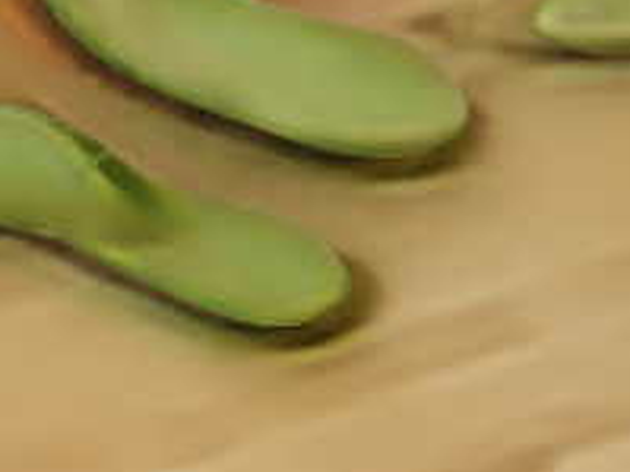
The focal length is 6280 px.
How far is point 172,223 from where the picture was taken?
1.878 feet

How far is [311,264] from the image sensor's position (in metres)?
0.571

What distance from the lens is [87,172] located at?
0.576 m

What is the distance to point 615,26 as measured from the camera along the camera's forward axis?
58.6cm

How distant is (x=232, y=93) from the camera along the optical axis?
582 millimetres

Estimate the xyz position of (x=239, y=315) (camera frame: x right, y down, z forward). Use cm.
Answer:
(-0.7, 0.7, 57.1)

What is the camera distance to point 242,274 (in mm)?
570

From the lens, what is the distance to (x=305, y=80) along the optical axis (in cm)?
58.0

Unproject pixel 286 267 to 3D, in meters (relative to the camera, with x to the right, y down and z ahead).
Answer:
(-0.003, 0.003, 0.570)

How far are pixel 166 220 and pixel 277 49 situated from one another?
21 millimetres

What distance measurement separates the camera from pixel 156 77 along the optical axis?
1.918 feet
